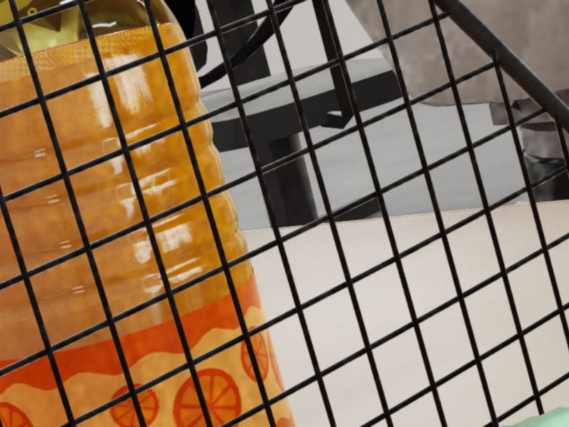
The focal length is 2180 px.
How far is it from the spot at (x=49, y=353) over to the spot at (x=533, y=130), in cm? Number only.
Answer:
61.1
How far is it from the spot at (x=525, y=313) over to the spot at (x=402, y=225), in cm? Number only.
Answer:
18.7
How far is it from the spot at (x=424, y=352) over to the spot at (x=273, y=301), in cm? Number only.
Answer:
35.6
Please report the distance between the lens and the spot at (x=409, y=360). (in cm) Number only.
Answer:
62.6
camera to the spot at (x=49, y=353) distance pls
(in cm) Number only.
Answer:
34.6
Give me the depth of the spot at (x=424, y=352). (in cm) Number only.
Answer:
40.0
What's the depth of the spot at (x=402, y=225) in this frame, in cm? Number only.
Answer:
82.8
